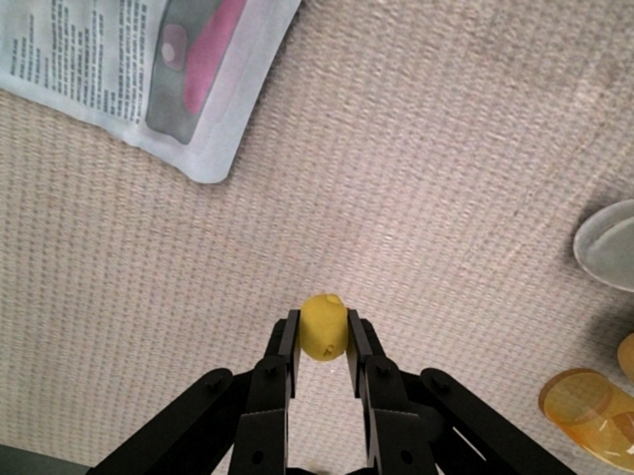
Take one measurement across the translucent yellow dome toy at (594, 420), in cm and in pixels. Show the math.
True size ~ 6.7 cm
Edge pixels: (577, 444), (619, 387)
Size in the image = sqrt((619 - 577)**2 + (444 - 387)**2) = 71 px
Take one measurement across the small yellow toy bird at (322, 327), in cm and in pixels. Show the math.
True size ~ 2.5 cm
Edge pixels: (299, 327), (347, 327)
Size in the image = 347 - 299 = 48 px
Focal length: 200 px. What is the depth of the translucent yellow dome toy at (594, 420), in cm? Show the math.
Distance from the camera = focal length * true size / size in the image = 200 * 6.7 / 71 = 18.9 cm
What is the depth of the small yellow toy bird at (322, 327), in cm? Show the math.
Distance from the camera = focal length * true size / size in the image = 200 * 2.5 / 48 = 10.4 cm
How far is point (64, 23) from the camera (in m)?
0.135
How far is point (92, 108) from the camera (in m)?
0.144
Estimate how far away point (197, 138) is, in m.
0.148
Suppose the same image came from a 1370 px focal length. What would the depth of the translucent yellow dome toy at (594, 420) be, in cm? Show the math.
Distance from the camera = focal length * true size / size in the image = 1370 * 6.7 / 71 = 129.3 cm
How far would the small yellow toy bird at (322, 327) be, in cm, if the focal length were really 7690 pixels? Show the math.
Distance from the camera = focal length * true size / size in the image = 7690 * 2.5 / 48 = 400.5 cm
